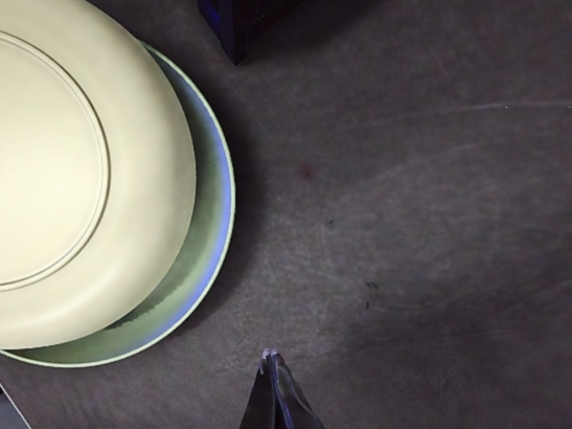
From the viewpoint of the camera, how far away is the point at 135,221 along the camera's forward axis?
13.2 centimetres

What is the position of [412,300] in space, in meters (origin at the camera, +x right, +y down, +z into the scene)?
(0.081, 0.058, 0.199)

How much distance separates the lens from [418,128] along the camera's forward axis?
0.208 m

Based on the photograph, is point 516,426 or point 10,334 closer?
point 10,334

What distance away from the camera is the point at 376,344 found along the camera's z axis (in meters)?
0.194

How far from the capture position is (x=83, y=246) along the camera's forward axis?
4.89 inches

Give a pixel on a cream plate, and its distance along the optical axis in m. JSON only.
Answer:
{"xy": [22, 179], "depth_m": 0.119}

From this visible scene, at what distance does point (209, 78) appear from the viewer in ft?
0.630

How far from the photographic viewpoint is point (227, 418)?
176 mm

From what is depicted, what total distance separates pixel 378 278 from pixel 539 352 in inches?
4.61

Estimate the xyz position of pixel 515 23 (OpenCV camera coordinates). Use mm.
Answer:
(139, -117, 222)

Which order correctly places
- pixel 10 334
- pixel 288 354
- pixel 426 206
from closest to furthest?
1. pixel 10 334
2. pixel 288 354
3. pixel 426 206

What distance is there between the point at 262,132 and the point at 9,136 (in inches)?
5.25

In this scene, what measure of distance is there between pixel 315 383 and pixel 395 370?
0.178 ft

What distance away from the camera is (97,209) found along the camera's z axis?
0.413 feet

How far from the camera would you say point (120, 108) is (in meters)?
0.132

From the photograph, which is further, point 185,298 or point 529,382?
point 529,382

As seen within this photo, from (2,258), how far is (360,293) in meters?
0.200
